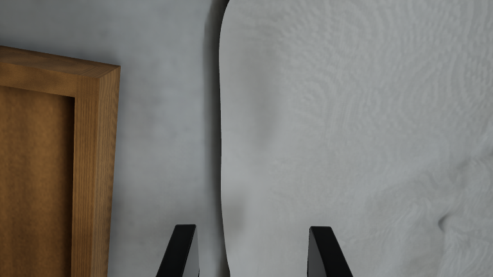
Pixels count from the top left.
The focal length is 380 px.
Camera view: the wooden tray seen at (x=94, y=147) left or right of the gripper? Left, I think.
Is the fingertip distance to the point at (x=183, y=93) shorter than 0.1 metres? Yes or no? yes
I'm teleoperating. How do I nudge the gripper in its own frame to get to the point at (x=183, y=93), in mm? It's 28 millimetres left, 45 millimetres up and 41 millimetres forward in the gripper's frame.
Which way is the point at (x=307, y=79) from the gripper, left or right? My answer: right.
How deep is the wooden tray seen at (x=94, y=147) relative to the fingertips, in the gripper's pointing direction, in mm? Estimated 16 millimetres.
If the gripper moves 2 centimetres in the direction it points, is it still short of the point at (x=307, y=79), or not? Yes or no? yes
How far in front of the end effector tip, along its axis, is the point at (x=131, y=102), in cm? I'd say 4.1 centimetres.
